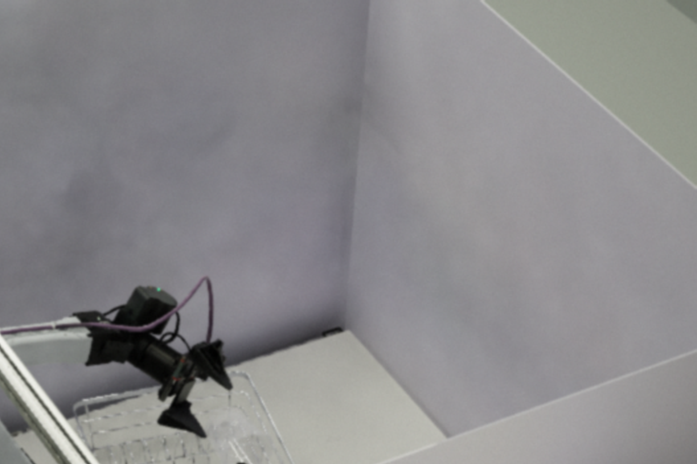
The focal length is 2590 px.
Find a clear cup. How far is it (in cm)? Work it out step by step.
Pixel: (233, 444)
Endpoints: (214, 452), (260, 430)
Size in the image = sqrt((260 - 214)**2 + (452 - 430)**2) = 51 px
Real size ~ 7.8 cm
Distance from the camera = focal length * real size / size in the image = 2590 * 7.8 / 51 = 396.1 cm
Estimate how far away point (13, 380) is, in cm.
306.6
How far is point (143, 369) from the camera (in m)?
4.061
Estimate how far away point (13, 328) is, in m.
3.949
